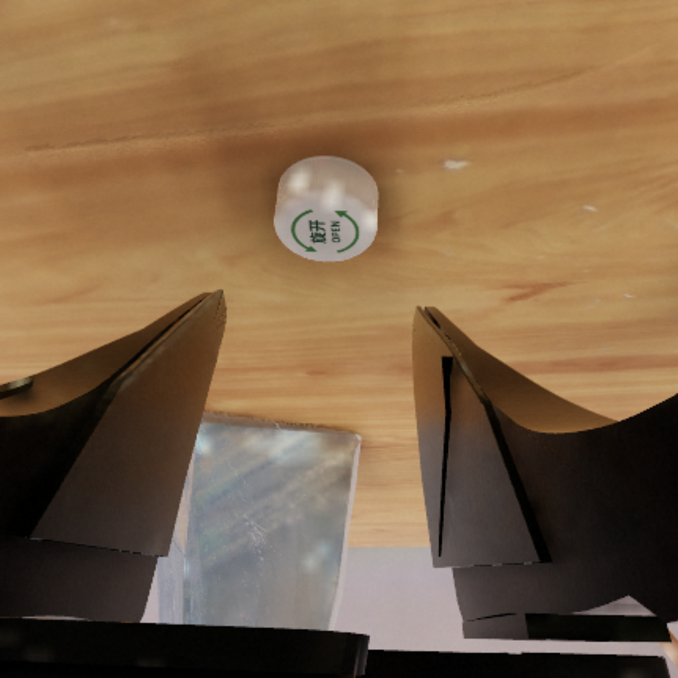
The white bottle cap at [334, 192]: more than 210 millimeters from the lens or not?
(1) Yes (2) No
2
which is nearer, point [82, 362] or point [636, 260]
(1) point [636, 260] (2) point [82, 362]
2
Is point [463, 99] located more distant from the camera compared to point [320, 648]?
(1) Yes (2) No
1
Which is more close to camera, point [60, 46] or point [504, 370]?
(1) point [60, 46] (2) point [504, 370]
2
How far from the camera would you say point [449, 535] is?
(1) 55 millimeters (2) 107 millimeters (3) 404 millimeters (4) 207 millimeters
2
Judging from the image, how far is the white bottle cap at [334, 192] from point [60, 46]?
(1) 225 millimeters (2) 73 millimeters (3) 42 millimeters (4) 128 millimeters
2
